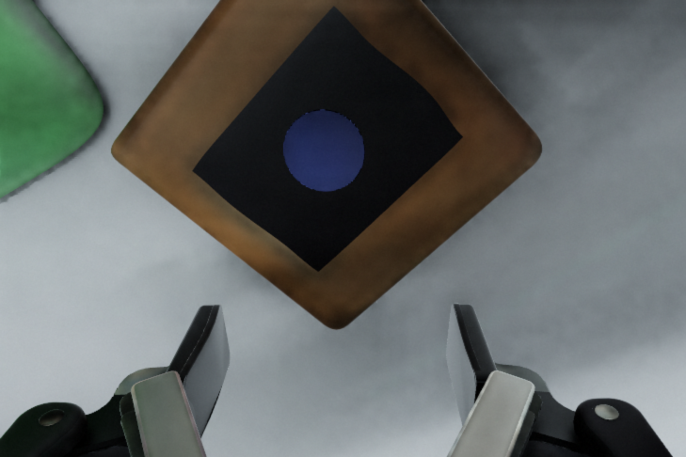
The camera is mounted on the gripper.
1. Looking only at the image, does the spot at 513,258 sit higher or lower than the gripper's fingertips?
The spot at 513,258 is higher in the image.
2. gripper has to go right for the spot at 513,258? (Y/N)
Y
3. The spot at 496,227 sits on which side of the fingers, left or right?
Looks like right.
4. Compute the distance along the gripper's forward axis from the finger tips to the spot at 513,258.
That'd be 1.5 inches.
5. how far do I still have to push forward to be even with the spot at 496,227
1.6 inches more.
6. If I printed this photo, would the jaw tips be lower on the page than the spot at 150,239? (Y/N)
Y.
